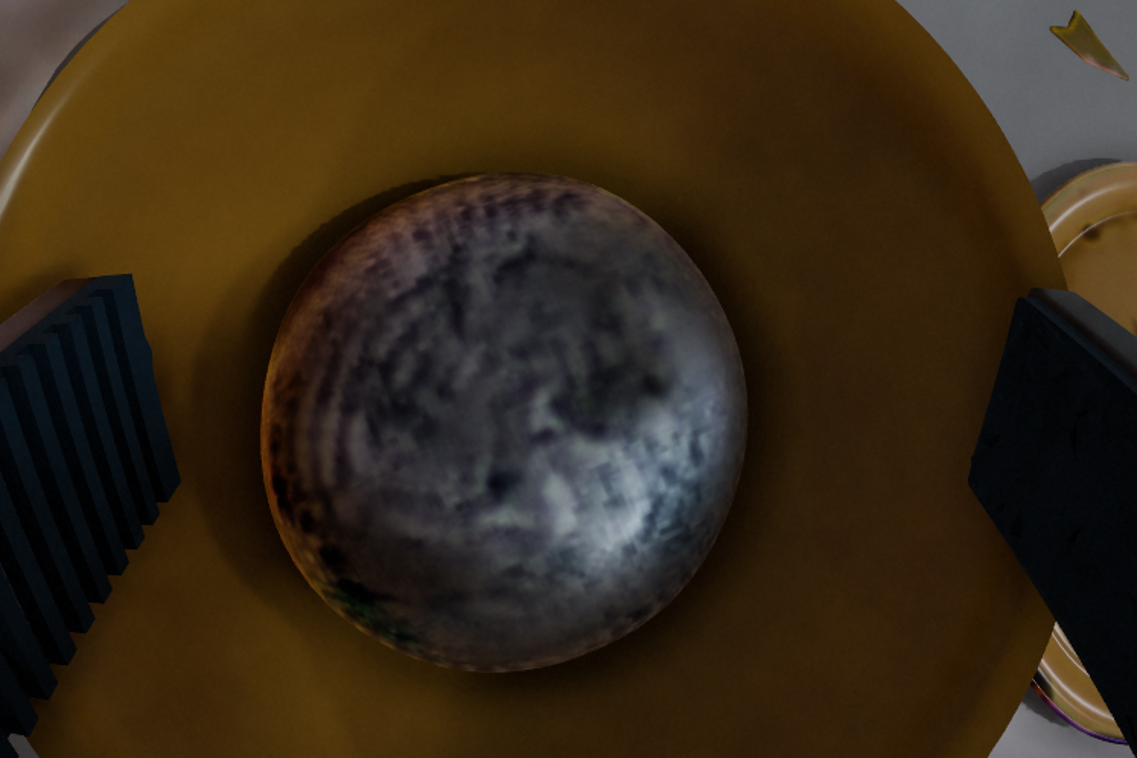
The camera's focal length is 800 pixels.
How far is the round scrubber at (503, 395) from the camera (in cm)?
12.5
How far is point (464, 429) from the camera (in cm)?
11.3
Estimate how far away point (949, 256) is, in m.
0.102
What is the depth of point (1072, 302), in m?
0.067
